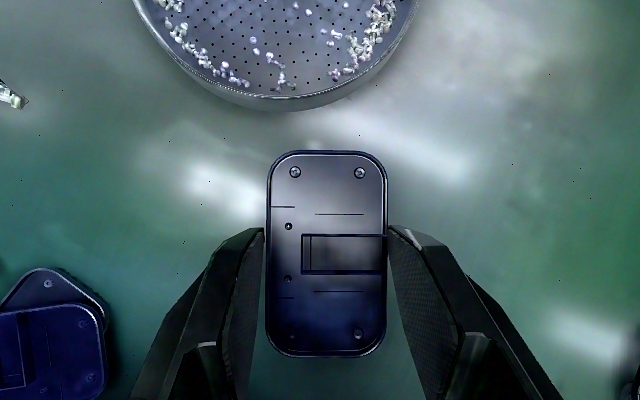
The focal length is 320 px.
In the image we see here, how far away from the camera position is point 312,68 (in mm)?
133

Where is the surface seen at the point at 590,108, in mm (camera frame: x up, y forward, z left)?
(43, 149, -127)

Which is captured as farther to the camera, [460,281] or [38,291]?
[38,291]

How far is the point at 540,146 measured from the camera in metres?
0.147

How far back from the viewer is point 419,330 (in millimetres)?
76

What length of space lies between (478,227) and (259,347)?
0.113 meters

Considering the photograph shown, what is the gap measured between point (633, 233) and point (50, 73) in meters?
0.273

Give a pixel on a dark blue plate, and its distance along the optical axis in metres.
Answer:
(339, 311), 0.108 metres

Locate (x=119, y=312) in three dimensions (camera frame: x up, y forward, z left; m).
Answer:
(-0.049, 0.137, 0.087)

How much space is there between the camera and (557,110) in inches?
5.82

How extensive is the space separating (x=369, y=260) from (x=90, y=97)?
13.6 cm

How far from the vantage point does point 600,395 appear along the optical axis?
14.8cm

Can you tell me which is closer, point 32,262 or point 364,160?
point 364,160

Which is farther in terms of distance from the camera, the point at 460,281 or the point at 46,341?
the point at 46,341

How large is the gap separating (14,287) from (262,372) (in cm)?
10.9

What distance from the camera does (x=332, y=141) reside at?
0.142m

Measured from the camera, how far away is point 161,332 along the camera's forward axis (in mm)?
64

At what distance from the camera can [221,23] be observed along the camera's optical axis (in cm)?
13.1

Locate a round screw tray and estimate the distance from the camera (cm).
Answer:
(269, 25), 13.2 cm
